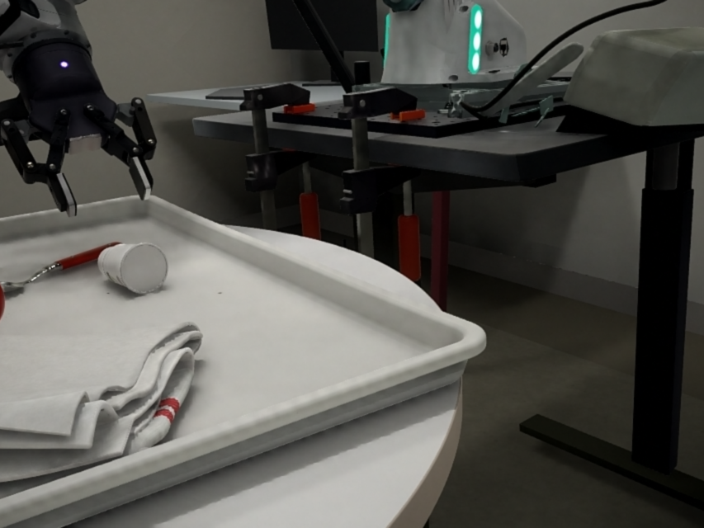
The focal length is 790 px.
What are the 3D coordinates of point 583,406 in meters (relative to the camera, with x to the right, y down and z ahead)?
(0.590, 0.363, 2.021)

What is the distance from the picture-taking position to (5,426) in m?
0.391

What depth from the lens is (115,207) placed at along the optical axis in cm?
98.9

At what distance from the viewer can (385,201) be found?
970 mm

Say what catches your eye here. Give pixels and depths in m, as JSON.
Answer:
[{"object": "white seasoning bottle", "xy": [132, 261], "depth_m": 0.696}, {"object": "white angular box", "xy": [650, 99], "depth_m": 0.741}, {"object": "spoon", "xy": [87, 256], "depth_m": 0.809}]

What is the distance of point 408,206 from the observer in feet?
2.959

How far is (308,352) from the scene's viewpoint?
562mm

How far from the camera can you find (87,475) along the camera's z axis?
37.1 centimetres

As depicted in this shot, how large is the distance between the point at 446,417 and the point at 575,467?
139.9cm

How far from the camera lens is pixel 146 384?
0.465 meters

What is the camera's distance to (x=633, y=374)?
218.2cm

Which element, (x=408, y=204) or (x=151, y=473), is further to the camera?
(x=408, y=204)

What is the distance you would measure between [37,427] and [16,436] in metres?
0.015

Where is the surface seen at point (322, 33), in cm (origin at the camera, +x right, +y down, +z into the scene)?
(-5.0, -38.6, 132.4)

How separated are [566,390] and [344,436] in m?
1.767

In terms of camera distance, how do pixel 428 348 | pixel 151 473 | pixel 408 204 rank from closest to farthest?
pixel 151 473 < pixel 428 348 < pixel 408 204

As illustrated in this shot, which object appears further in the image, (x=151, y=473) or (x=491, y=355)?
(x=491, y=355)

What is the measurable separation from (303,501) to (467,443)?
1538 millimetres
